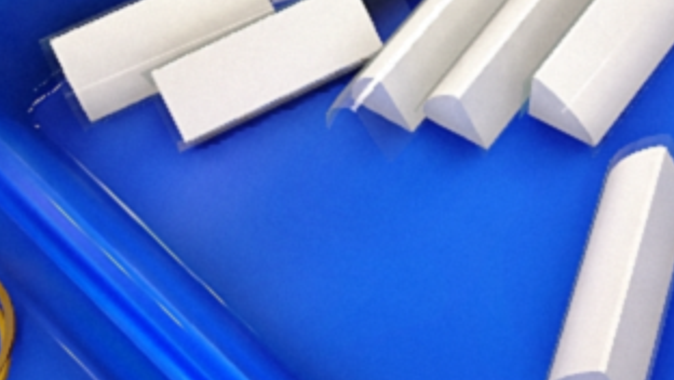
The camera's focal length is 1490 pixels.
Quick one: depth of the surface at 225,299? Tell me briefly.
It's roughly 342 mm from the lens.

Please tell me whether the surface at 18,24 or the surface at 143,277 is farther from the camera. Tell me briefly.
the surface at 18,24

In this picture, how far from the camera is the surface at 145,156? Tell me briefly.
370 mm.

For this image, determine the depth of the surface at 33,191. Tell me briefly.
Roughly 334 mm.

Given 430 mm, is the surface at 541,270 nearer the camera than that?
yes

